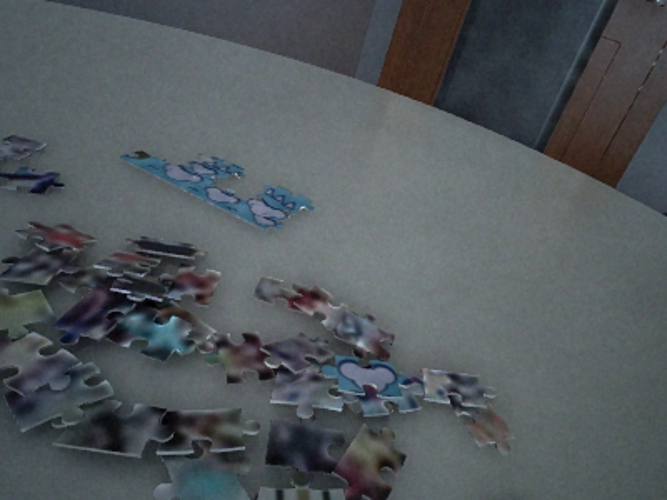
What's the camera depth reading for the surface at (224, 35) (cm)?
122.5 centimetres from the camera.
How far is the surface at (576, 397) from the surface at (224, 35) (cm)?
They're about 122.0 centimetres apart.
Is distance camera to the surface at (254, 300) smaller than 8 centimetres? Return a boolean.
False
Is the surface at (576, 397) less than 9 centimetres out from the lens? Return a boolean.
False
how far is it the surface at (237, 414) to the surface at (190, 49)
Use cm.
39.5 centimetres
